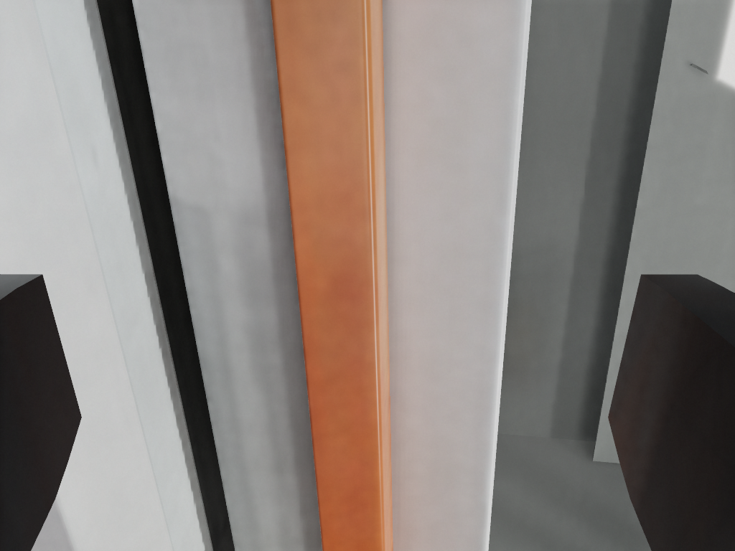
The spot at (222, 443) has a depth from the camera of 26.4 centimetres.
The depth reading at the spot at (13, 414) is 6.9 centimetres.
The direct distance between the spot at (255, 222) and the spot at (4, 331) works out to 14.8 centimetres.
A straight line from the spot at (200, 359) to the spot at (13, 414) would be 17.8 centimetres long.
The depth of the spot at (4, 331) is 6.7 centimetres.
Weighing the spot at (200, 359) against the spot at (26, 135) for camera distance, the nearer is the spot at (26, 135).
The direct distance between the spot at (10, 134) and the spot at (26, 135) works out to 0.4 centimetres.
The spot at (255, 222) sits 21.4 centimetres from the camera.
